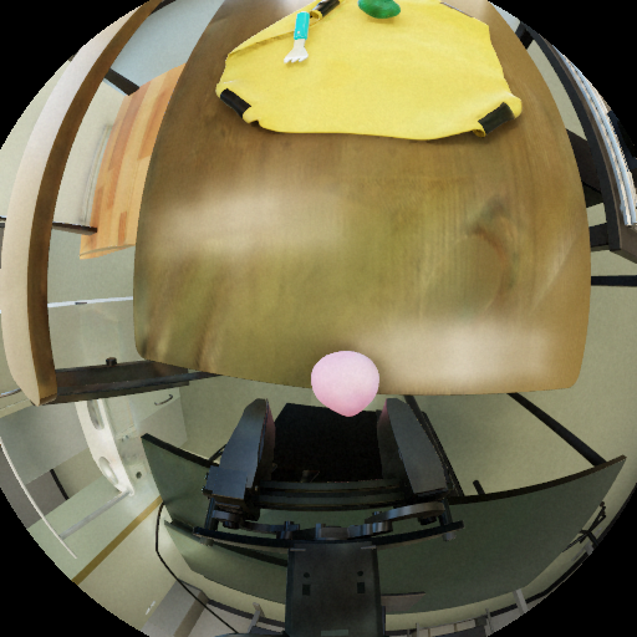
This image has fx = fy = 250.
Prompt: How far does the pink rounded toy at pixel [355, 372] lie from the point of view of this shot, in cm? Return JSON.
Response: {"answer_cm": 13.4}

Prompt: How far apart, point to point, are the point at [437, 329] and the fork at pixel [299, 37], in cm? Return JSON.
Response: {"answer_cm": 30.5}

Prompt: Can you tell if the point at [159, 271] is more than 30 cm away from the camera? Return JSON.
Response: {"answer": false}

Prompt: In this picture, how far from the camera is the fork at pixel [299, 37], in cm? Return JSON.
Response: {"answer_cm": 13.1}

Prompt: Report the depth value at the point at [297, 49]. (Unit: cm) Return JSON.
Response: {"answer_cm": 13.8}

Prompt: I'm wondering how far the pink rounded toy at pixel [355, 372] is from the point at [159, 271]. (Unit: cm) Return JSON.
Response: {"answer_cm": 18.6}

